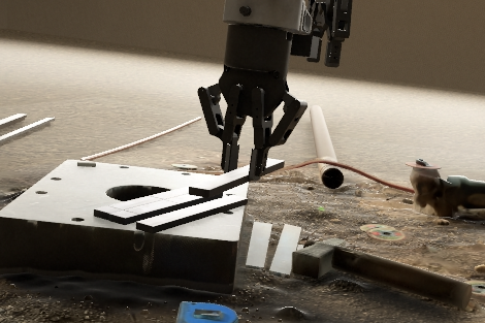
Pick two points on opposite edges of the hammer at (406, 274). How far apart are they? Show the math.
True size ~ 22.2 cm
Edges: (292, 251), (472, 288)
Apparent size = sqrt((472 - 292)**2 + (288 - 251)**2) = 184 px
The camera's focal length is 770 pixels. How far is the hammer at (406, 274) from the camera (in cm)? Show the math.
Distance from the camera = focal length * true size / apparent size = 770 * 22.2 / 184 = 92.9 cm
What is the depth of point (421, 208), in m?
1.386
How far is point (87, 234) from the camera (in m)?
0.889
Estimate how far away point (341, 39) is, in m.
1.167
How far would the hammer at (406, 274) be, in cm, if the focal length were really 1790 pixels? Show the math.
Distance from the camera = focal length * true size / apparent size = 1790 * 22.2 / 184 = 216.0 cm
